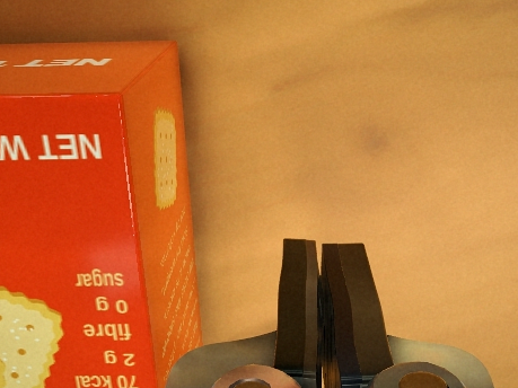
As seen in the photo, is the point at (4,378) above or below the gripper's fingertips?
The point at (4,378) appears below the gripper's fingertips in the photo.
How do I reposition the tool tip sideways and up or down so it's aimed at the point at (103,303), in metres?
Roughly 0.043m left and 0.012m down.
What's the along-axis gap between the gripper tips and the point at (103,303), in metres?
Roughly 0.018m ahead of the tips.
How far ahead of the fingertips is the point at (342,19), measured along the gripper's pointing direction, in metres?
Around 0.078m forward.
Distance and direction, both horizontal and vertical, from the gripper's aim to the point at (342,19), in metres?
0.008m right and 0.036m up to line up with the point at (342,19).
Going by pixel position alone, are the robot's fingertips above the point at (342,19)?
No.
